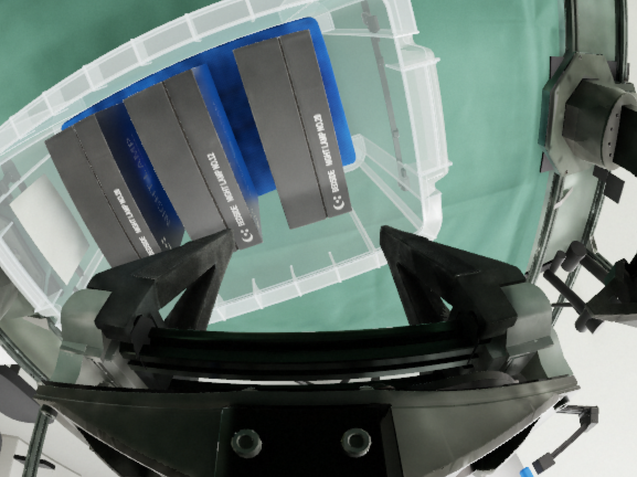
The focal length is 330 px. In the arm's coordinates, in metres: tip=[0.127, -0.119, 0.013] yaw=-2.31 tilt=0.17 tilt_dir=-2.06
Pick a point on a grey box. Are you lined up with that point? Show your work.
Grey box: at (290, 184)
Going straight down, the gripper lands at: (284, 167)
Error right in the image ≈ 0.005 m
Error up in the image ≈ -0.014 m
Image right, in the arm's axes = (cos(yaw), sin(yaw)) = (cos(-2.31), sin(-2.31)) = (-0.674, -0.739)
Image up, in the arm's axes = (-sin(yaw), cos(yaw)) = (0.739, -0.674)
Move = error right * image right + error up * image up = 0.005 * (-0.674, -0.739) + (-0.014) * (0.739, -0.674) = (-0.014, 0.006) m
New position = tip + move = (0.127, -0.119) + (-0.014, 0.006) = (0.113, -0.113) m
Distance to move = sqrt((-0.014)^2 + 0.006^2) = 0.015 m
Lined up (within 0.02 m)? 0.015 < 0.02, so yes
